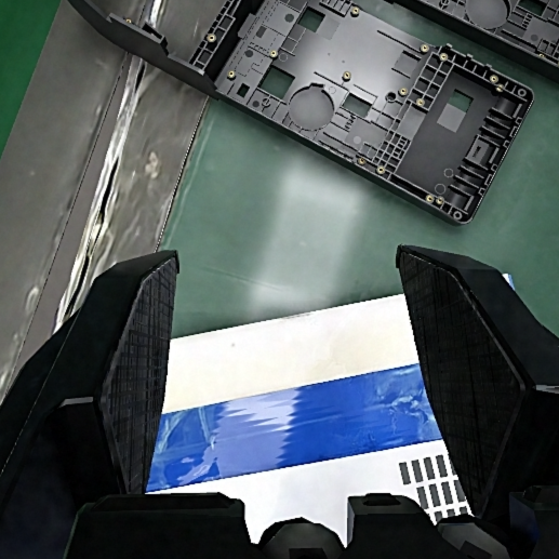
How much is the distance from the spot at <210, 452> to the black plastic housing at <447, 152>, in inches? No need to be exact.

about 7 inches

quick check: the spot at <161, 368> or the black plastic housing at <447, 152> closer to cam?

the spot at <161, 368>

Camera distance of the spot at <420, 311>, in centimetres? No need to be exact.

about 10 centimetres

